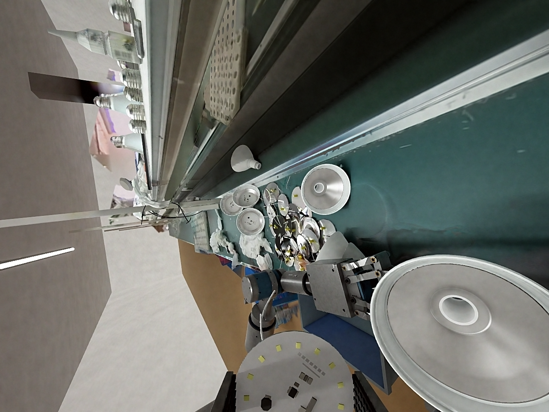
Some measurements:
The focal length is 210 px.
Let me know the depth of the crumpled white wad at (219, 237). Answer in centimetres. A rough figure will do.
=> 132 cm.
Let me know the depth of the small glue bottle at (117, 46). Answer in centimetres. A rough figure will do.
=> 21 cm.
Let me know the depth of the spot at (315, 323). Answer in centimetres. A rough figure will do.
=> 155 cm.
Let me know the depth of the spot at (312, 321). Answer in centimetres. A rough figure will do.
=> 157 cm.
